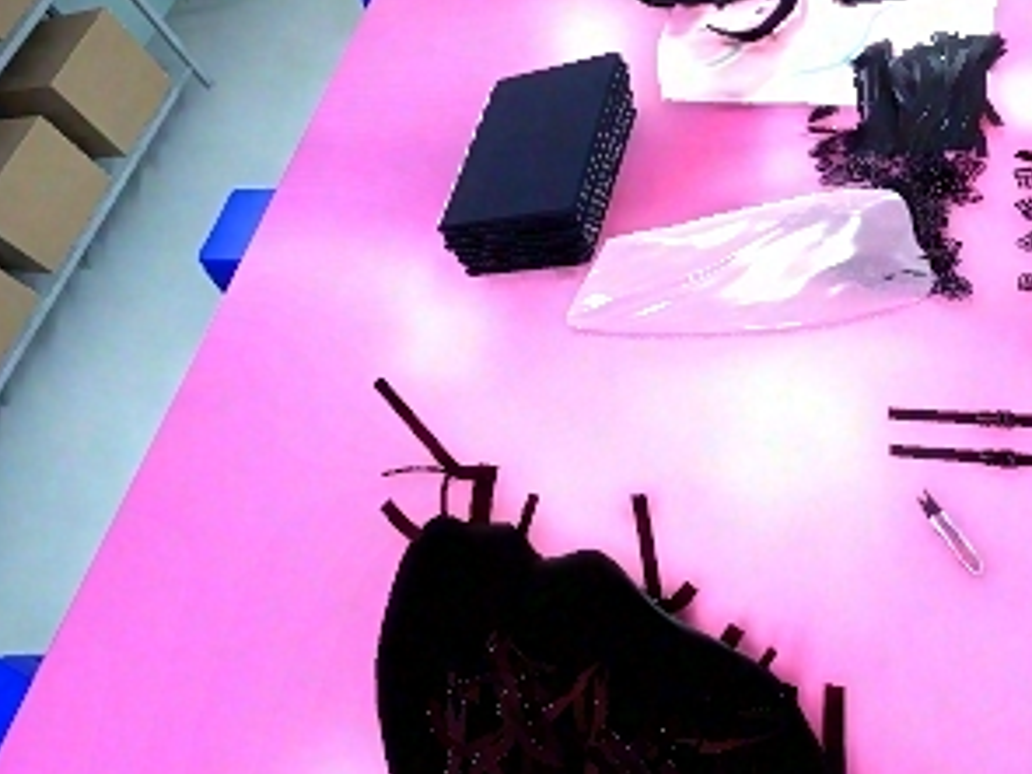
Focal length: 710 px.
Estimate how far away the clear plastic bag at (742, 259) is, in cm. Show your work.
Physical span ≈ 19.5 cm
Edges: (733, 213), (756, 332)
Apparent span = √((756 - 733)² + (332 - 213)²) = 121 px
Distance from the camera = focal length × physical span / apparent span = 710 × 19.5 / 121 = 114.4 cm
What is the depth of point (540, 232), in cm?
116.3
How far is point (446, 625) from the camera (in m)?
0.982
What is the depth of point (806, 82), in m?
1.213
